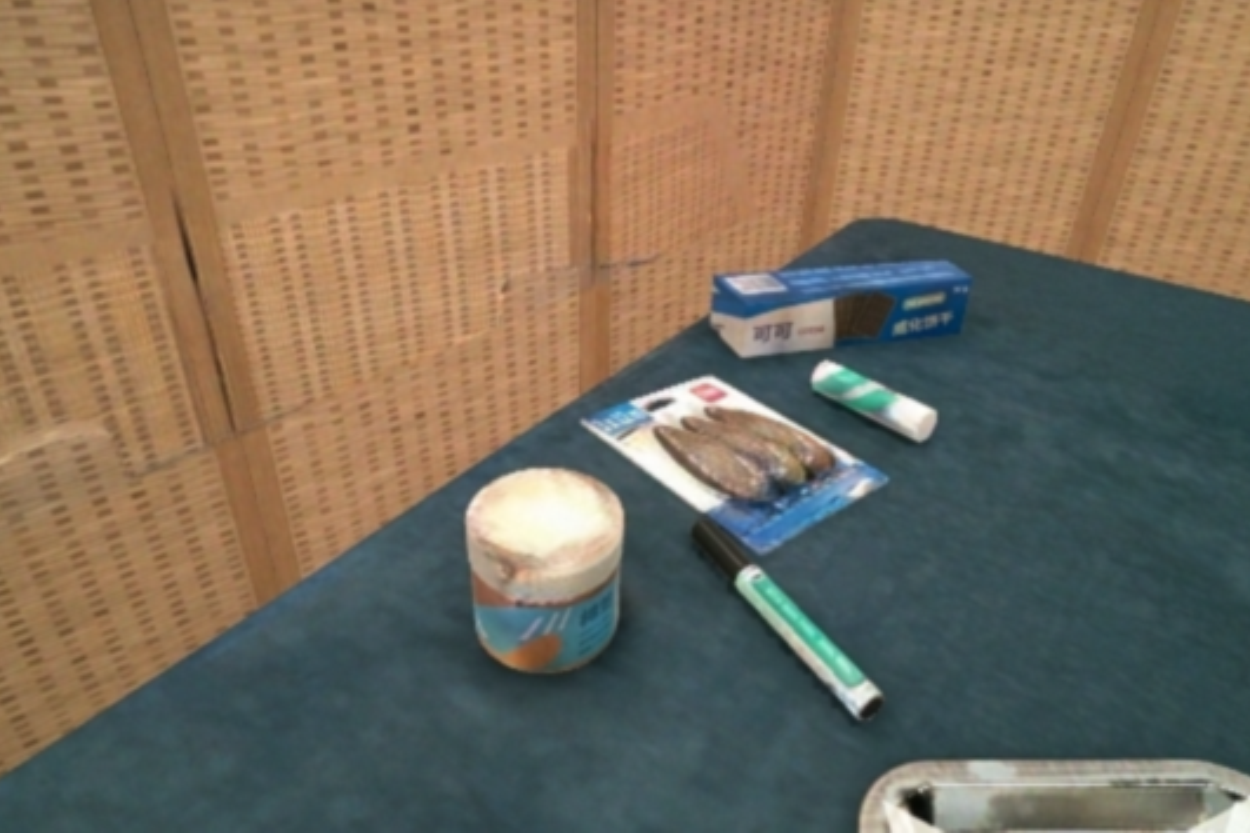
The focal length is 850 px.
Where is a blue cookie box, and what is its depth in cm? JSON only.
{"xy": [905, 297], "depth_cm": 71.8}
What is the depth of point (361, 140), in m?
0.90
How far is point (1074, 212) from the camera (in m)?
1.51
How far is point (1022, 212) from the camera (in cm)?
150.6
